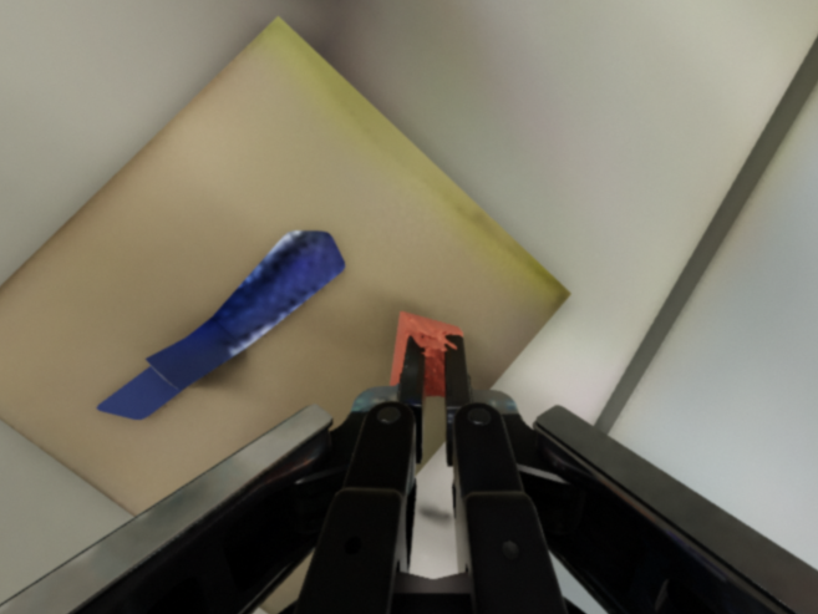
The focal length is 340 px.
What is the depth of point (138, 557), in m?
0.050
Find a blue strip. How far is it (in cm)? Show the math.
Location: (299, 273)
Opposite edges: (112, 414), (332, 237)
Apparent span = √((332 − 112)² + (414 − 237)²) = 282 px
Physical span ≈ 11.1 cm
Distance from the camera = focal length × physical span / apparent span = 340 × 11.1 / 282 = 13.4 cm
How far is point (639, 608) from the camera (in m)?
0.062
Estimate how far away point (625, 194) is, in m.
0.188
